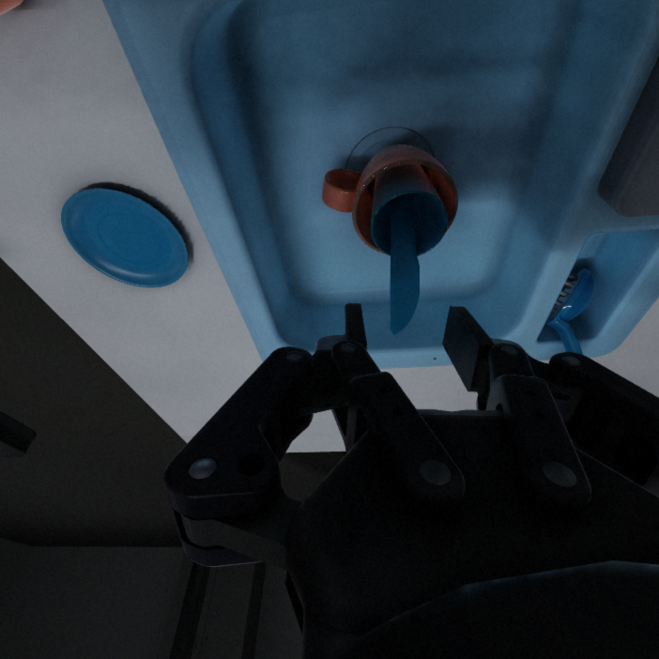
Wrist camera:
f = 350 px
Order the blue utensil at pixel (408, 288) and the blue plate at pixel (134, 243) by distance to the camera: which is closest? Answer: the blue utensil
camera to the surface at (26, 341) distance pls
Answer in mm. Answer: 1517 millimeters
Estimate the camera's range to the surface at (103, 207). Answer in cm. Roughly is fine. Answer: 29 centimeters
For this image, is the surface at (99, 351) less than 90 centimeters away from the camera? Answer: yes
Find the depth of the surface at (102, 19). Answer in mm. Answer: 204 millimeters
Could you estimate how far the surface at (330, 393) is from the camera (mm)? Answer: 120 millimeters
